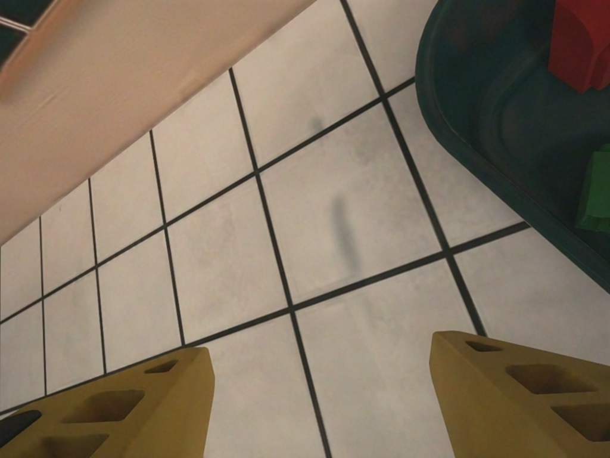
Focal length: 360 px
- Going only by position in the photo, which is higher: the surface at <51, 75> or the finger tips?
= the surface at <51, 75>
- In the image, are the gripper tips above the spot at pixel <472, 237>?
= no
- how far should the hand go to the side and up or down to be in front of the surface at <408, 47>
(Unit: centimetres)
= 6.0 to the right, 7.1 up
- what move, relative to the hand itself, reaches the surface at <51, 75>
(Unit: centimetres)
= 18.2 to the left, 5.4 up, 21.5 forward
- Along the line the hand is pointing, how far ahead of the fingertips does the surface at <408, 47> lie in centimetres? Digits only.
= 17.0
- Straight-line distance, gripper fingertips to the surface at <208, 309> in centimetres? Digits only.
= 18.8
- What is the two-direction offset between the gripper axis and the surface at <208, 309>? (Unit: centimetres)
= 7.1 to the left, 9.9 down
